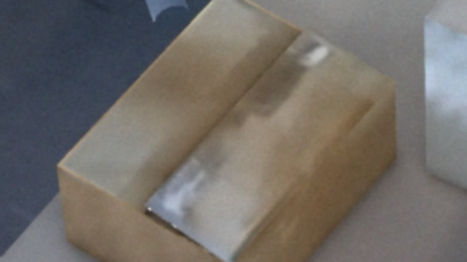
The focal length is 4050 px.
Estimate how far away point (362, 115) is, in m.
4.609
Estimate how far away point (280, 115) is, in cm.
459.2
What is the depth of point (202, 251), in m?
4.494
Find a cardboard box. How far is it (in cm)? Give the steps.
Pixel: (178, 197)
Edges: (137, 79), (322, 241)
Span in pixels = √((322 − 137)² + (241 − 79)²) = 246 px
Physical span ≈ 28.2 cm
Depth = focal length × physical span ÷ span in pixels = 4050 × 28.2 ÷ 246 = 464.3 cm
